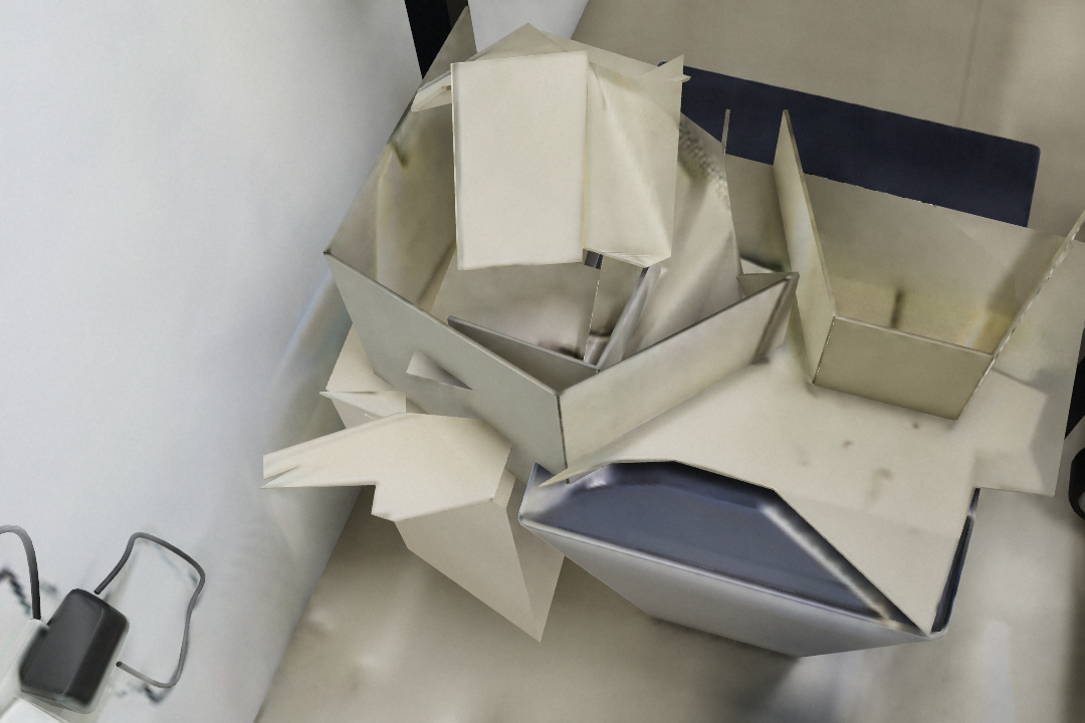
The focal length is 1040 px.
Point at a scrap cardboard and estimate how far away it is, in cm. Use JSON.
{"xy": [487, 121], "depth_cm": 56.3}
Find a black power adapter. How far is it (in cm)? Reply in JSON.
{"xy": [84, 620], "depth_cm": 64.6}
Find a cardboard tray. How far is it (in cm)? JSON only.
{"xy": [887, 360], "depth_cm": 64.3}
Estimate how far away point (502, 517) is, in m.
0.755
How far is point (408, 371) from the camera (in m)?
0.669
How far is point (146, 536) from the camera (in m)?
0.716
